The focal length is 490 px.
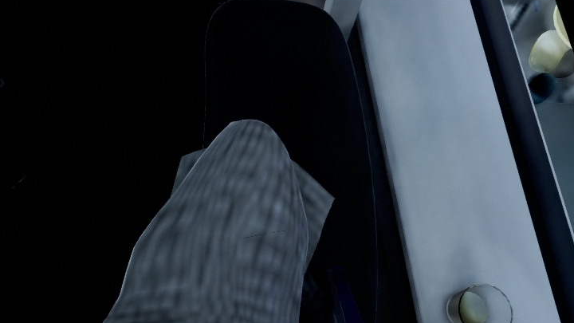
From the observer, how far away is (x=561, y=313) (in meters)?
0.63

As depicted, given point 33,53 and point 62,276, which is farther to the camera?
point 33,53

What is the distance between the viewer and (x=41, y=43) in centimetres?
47.8

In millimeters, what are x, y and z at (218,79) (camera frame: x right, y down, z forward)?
(-39, -46, 271)

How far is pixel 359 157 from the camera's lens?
262 millimetres

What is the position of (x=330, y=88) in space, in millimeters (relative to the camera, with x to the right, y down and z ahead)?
(24, -41, 273)

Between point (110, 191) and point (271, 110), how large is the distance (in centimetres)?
23.4

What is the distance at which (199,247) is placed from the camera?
0.15 m

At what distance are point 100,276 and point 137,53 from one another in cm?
21.9

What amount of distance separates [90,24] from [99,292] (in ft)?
0.88

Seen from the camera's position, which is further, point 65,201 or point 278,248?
point 65,201

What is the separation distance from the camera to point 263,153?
0.527 feet

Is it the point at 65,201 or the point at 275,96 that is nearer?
the point at 275,96

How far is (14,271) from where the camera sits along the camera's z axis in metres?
0.42

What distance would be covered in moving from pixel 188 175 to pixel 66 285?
0.31 m

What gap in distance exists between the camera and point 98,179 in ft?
1.44

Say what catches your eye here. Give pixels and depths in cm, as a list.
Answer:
- clear cup [478,311]: 75.6 cm

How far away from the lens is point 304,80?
27.4 cm
